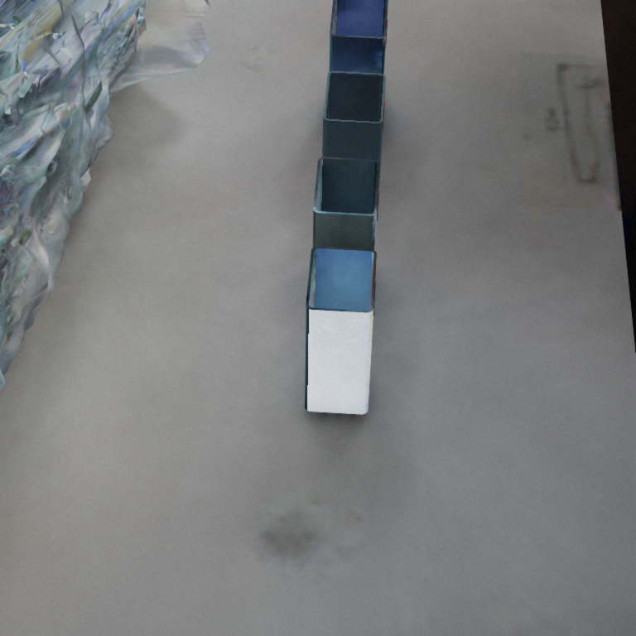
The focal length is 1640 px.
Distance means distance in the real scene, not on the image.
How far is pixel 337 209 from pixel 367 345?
10.7 cm

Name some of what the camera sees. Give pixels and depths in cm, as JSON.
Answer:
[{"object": "empty case", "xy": [338, 208], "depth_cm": 81.7}]

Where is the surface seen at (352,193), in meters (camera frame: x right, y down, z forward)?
(0.017, -0.062, 0.810)

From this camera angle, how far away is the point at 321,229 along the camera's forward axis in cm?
77.4

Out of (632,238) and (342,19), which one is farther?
(632,238)

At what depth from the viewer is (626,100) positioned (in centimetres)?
139.7

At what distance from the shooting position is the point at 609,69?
4.581ft

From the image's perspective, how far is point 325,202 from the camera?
2.674 feet

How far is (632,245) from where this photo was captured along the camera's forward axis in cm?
106.6

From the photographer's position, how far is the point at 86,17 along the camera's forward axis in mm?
810

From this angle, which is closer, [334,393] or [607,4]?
[334,393]

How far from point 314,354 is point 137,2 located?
0.217m

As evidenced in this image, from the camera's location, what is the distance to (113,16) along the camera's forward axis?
2.732 feet

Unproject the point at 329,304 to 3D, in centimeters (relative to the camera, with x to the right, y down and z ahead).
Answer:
(0.5, -0.6, 77.4)

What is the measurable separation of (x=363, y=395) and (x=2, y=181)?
19.1 centimetres

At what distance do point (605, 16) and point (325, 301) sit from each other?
692 mm

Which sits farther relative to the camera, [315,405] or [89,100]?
[89,100]

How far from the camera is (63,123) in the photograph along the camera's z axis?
76.5 centimetres
